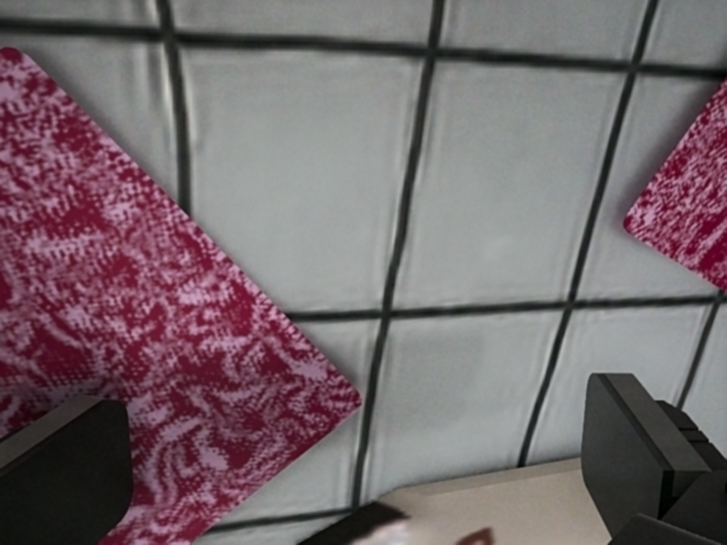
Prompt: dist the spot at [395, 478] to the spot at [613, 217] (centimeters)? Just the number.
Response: 7.0

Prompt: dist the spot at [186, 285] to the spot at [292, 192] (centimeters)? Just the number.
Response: 2.3

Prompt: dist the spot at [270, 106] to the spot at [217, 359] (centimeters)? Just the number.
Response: 4.6

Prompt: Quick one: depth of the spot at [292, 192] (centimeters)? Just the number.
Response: 13.4

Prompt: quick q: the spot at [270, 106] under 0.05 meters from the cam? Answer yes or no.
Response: no

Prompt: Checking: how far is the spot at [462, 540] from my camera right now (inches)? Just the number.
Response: 7.1

